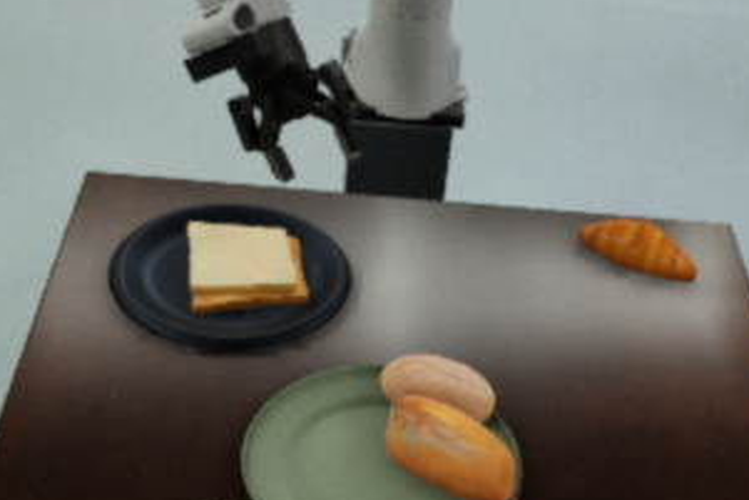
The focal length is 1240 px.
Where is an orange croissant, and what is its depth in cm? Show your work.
Pixel: (668, 257)
Opposite edges: (582, 227), (693, 264)
Span in pixels = sqrt((693 - 582)^2 + (264 - 227)^2) = 117 px
Physical span ≈ 14.4 cm
Depth = focal length * physical span / span in pixels = 1240 * 14.4 / 117 = 152.6 cm
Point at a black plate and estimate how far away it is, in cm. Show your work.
Pixel: (150, 302)
Opposite edges: (107, 277), (353, 277)
Span in pixels = 353 - 107 = 246 px
Physical span ≈ 26.4 cm
Depth = focal length * physical span / span in pixels = 1240 * 26.4 / 246 = 133.1 cm
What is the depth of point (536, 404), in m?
1.293
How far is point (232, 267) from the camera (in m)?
1.341
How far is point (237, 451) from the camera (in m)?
1.181
